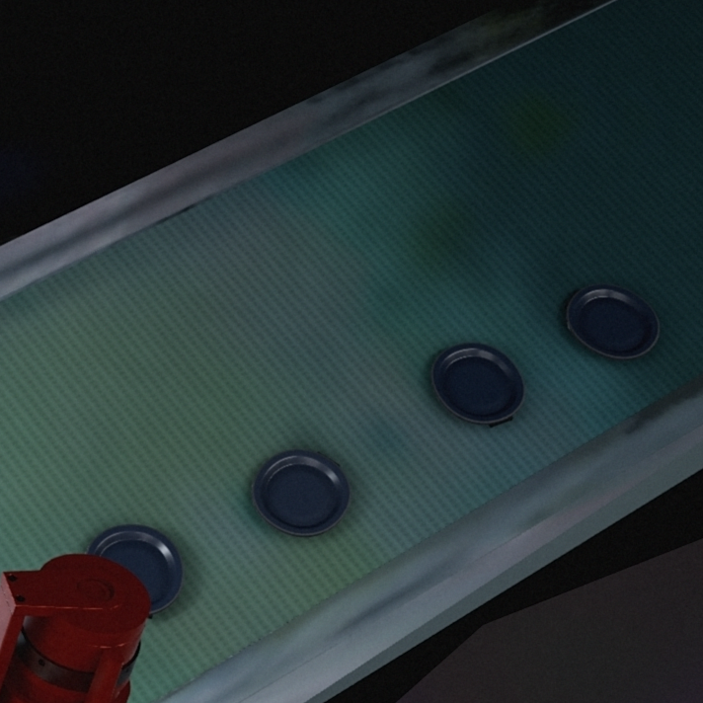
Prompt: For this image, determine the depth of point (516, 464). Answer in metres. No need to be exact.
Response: ~1.9 meters

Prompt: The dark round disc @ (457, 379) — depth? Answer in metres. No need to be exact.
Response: ~1.9 meters

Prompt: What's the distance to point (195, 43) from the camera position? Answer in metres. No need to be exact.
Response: ~2.0 meters

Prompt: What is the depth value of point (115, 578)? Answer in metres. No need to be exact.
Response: ~1.4 meters

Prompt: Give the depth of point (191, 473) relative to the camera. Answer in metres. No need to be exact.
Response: ~1.8 meters

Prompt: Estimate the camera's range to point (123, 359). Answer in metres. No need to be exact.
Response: ~1.8 meters

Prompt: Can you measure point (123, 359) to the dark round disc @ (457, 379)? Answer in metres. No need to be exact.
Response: ~0.2 meters

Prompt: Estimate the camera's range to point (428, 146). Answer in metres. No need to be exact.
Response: ~2.0 meters

